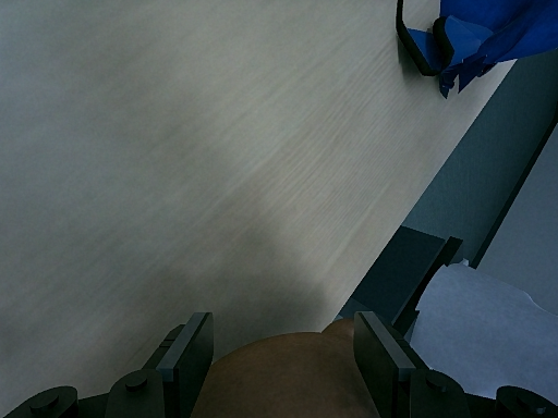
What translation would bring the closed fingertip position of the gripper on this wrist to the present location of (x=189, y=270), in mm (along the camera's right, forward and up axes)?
(-45, 14, 24)

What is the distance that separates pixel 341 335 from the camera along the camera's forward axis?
0.498ft

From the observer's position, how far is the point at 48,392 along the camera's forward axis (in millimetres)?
63

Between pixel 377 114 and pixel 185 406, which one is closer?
pixel 185 406

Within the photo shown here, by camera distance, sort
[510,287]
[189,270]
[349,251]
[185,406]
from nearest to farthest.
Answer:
[185,406] → [189,270] → [349,251] → [510,287]

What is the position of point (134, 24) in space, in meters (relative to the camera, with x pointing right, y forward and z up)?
(-0.048, 0.088, 0.062)

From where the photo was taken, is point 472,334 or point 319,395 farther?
point 472,334

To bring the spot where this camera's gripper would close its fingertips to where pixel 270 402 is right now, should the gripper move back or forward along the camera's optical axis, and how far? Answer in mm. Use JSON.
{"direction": "back", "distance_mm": 17}

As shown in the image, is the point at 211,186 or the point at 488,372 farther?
the point at 488,372

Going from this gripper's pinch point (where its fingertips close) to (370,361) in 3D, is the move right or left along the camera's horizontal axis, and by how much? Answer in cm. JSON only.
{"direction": "right", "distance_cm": 3.0}

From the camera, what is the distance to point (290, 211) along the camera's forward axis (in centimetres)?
15.7

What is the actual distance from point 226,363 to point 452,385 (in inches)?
3.65

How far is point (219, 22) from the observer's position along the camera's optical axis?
0.343 ft

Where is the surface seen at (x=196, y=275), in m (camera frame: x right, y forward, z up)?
(-0.040, 0.129, -0.033)

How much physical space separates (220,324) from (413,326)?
27.4 cm

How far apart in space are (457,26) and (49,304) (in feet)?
0.941

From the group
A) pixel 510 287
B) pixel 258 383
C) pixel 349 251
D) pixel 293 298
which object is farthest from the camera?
pixel 510 287

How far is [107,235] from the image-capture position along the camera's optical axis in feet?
0.327

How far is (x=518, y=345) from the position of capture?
266 millimetres

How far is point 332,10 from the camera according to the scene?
0.451 ft

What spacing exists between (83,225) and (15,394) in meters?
0.066

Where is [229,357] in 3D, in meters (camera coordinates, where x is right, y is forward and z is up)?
(-0.024, 0.128, -0.072)

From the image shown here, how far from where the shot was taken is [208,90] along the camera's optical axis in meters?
0.109

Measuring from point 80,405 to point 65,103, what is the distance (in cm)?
8.6

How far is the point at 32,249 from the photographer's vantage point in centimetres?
8.7

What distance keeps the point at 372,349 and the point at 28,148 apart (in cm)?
12.8

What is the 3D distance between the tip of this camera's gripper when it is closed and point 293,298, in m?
0.072
